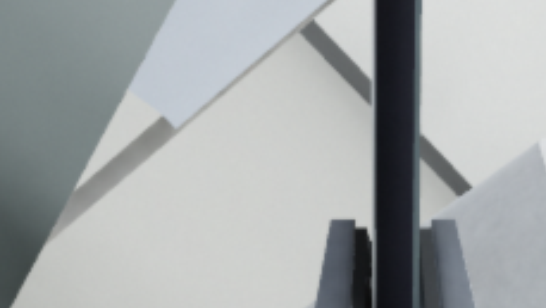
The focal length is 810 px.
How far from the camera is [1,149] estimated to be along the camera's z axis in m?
0.29

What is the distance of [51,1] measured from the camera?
379 millimetres

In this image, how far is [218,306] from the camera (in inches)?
67.09

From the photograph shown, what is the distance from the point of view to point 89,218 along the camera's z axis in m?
1.57

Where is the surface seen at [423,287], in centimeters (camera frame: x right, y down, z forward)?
(2.2, 2.0, 11.7)

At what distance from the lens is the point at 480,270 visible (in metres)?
0.28

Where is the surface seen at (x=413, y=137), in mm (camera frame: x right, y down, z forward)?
(18, -2, 102)

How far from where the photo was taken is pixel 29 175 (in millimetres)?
295

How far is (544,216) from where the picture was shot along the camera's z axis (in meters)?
0.28

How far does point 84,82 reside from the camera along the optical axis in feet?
1.17

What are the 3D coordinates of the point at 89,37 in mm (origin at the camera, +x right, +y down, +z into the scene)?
(-83, -54, 385)

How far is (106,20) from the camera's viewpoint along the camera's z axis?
0.41 m
